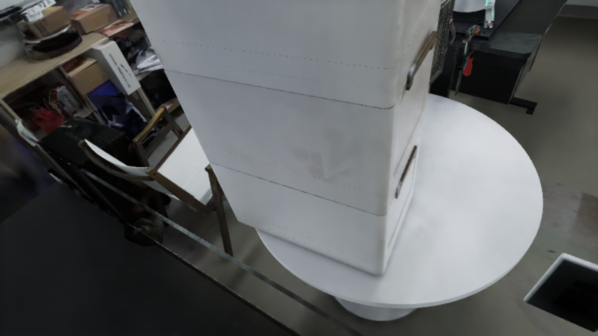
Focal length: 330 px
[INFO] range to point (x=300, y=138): 0.61 m
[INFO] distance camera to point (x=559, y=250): 1.57 m
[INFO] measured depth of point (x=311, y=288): 1.63 m
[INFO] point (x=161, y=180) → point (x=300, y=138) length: 0.86 m
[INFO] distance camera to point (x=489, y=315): 1.43 m
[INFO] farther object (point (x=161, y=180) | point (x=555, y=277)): Point (x=161, y=180)
